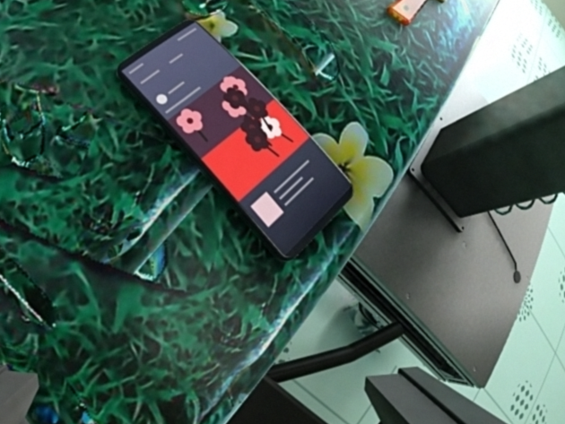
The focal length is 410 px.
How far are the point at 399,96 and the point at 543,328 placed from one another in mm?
1654

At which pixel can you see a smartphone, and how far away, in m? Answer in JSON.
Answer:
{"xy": [171, 70], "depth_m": 0.245}

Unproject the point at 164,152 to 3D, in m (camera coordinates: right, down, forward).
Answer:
(-0.071, -0.037, 0.242)

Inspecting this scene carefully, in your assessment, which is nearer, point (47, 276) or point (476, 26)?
point (47, 276)

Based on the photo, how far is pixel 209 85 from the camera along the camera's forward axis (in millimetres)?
253

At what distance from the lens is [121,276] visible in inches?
8.56

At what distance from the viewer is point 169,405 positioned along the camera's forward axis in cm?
21.2

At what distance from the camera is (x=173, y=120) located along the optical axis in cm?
23.9

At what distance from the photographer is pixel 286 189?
0.847 ft

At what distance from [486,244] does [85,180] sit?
0.805 metres

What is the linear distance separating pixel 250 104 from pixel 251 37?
6.4cm

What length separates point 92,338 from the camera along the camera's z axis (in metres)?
0.204

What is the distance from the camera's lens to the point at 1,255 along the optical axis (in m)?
0.192

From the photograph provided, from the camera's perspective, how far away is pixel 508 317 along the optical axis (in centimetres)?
79.8

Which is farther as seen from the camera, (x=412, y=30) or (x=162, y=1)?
(x=412, y=30)

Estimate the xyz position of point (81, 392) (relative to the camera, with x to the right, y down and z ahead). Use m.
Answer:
(-0.111, 0.101, 0.194)

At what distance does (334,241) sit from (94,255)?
15.4cm

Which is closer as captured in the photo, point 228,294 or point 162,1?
point 228,294
